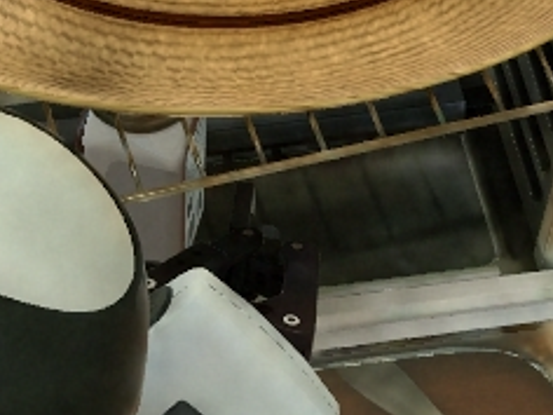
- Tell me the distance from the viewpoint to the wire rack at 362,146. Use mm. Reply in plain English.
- Roughly 630mm from the viewpoint.
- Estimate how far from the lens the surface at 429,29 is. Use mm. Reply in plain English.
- Depth: 653mm.
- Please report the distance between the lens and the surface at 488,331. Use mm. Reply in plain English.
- Its depth is about 807mm.
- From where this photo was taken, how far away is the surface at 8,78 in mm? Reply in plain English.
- Roughly 614mm from the viewpoint.
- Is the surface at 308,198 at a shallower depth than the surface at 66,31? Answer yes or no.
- No
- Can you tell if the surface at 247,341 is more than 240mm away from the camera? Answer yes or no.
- Yes
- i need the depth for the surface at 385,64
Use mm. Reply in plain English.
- 638mm from the camera.
